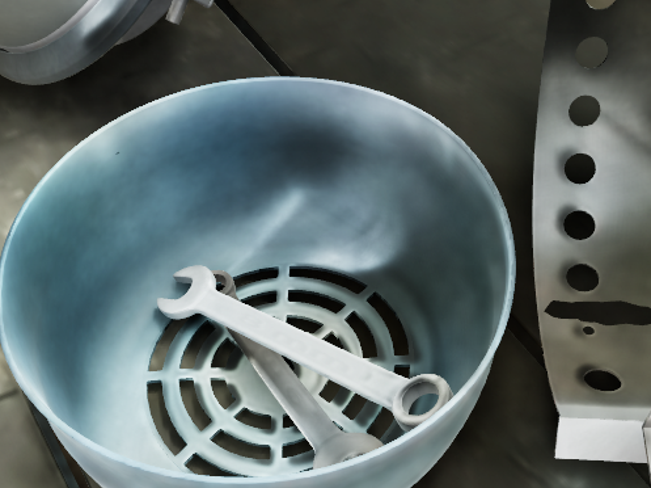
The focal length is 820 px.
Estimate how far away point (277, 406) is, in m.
0.268
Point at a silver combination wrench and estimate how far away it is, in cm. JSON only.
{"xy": [396, 400], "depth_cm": 21.8}
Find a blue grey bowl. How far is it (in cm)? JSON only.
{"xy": [452, 274], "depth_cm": 28.1}
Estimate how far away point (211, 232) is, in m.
0.300
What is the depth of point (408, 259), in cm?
29.5
